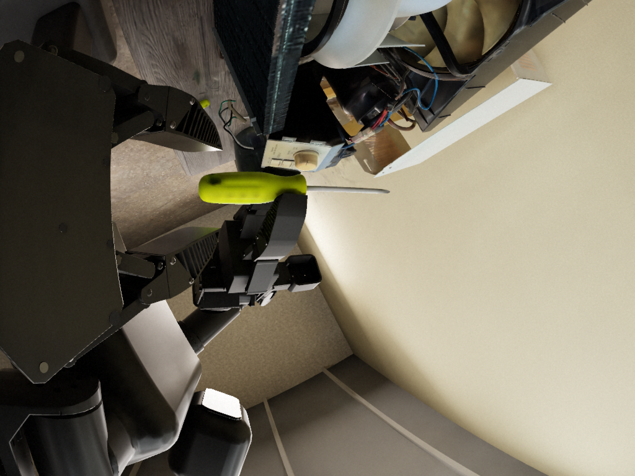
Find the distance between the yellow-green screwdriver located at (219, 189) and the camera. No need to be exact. The camera is 0.20 meters from the yellow-green screwdriver located at (219, 189).
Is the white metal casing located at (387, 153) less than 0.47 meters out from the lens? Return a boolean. false
